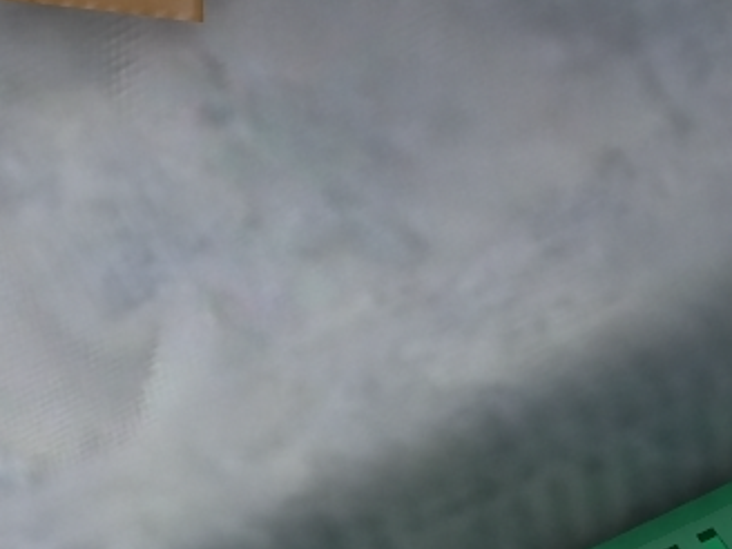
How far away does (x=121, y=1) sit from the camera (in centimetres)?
20.9

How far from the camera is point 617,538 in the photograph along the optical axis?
10.18 inches

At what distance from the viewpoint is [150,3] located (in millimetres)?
210

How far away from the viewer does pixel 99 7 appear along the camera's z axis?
21.0 cm
